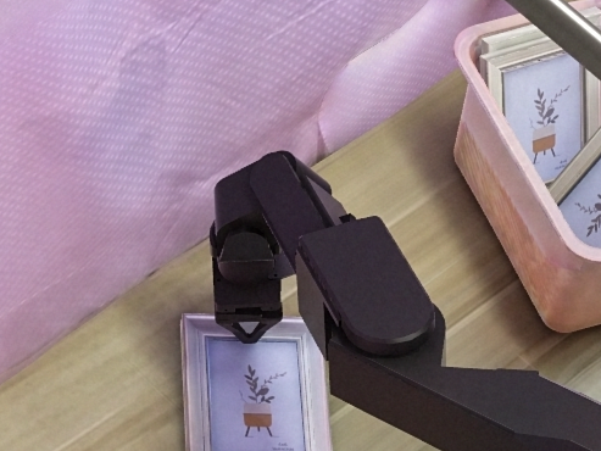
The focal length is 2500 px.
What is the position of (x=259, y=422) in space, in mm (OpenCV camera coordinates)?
(-42, 198, 2521)

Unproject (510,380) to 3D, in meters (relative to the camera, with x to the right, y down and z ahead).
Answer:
(0.179, 0.133, 2.142)

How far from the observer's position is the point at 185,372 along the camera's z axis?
253.3 centimetres

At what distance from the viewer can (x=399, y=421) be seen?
86.08 inches

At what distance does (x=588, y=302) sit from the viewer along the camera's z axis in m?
2.61

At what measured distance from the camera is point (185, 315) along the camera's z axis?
2.58 metres

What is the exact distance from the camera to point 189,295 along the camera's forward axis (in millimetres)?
2619

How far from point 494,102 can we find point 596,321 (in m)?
0.26

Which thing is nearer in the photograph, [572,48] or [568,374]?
[572,48]

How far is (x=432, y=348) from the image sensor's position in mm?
2177

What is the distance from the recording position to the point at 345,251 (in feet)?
7.37

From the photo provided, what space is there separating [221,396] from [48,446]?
0.18 meters

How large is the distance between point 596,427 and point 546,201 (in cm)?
48.2

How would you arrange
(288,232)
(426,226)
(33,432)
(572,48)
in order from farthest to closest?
(426,226) > (33,432) > (288,232) > (572,48)

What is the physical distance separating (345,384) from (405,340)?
0.08 metres

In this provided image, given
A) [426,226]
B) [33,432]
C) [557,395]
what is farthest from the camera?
[426,226]

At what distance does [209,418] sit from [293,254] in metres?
0.27

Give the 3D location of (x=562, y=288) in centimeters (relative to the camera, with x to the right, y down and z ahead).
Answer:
(27.1, 6.5, 259.4)

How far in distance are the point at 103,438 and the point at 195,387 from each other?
10.9cm

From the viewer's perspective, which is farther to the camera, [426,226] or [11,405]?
[426,226]

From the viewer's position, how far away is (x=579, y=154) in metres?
2.68

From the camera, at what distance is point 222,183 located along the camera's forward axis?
2.44 metres

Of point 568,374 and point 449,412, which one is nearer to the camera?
point 449,412
